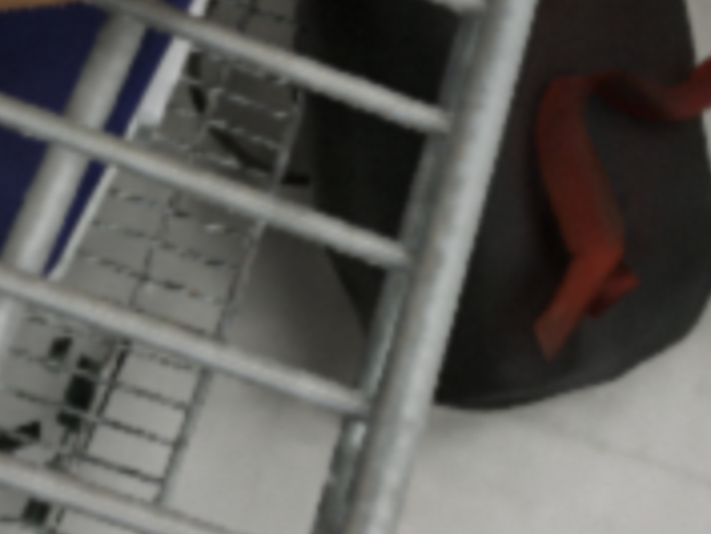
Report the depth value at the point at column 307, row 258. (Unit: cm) 102.3
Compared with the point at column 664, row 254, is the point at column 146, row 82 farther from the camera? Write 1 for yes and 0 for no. 0
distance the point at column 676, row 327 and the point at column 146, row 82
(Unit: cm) 45.3
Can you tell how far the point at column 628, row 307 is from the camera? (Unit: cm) 91.0
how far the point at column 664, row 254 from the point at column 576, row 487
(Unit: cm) 15.9
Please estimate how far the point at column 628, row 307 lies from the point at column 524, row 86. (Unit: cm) 15.9
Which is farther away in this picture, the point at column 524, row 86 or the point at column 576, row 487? point at column 576, row 487
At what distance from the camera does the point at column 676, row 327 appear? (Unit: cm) 99.7
